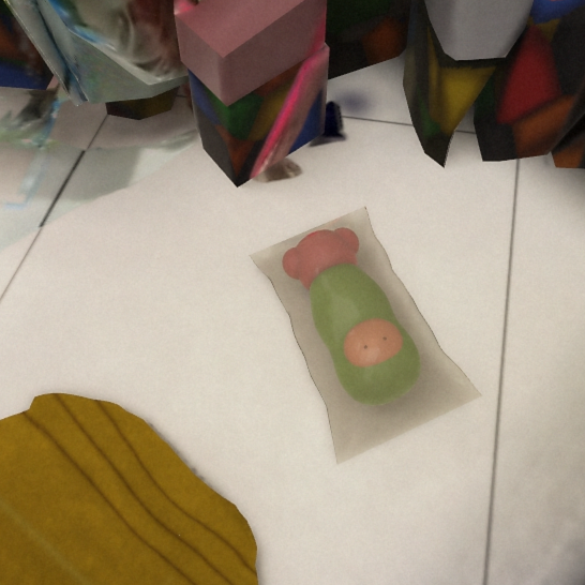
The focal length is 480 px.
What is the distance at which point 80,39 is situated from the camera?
1.096ft

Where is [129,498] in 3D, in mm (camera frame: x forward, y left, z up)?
(327, 105, -133)

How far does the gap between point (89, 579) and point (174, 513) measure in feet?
0.196

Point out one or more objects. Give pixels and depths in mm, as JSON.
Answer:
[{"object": "green toy", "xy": [408, 378], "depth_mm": 294}]

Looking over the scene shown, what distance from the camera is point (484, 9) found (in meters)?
0.294

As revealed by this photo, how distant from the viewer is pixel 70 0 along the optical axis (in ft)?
1.077

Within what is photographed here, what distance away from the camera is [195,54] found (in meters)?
0.325

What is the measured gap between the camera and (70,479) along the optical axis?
1.111 feet

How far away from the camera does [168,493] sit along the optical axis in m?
0.328

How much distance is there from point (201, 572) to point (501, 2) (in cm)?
39.9

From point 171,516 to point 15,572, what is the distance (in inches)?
4.05

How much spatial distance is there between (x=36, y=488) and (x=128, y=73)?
0.304m

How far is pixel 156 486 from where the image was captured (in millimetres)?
331

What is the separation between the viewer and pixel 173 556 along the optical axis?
309 mm

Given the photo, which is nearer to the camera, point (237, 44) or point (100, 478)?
point (237, 44)

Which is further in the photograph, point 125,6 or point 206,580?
point 125,6

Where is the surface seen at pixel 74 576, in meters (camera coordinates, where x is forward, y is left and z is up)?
(0.313, 0.133, -0.174)

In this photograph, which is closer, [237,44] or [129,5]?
[237,44]
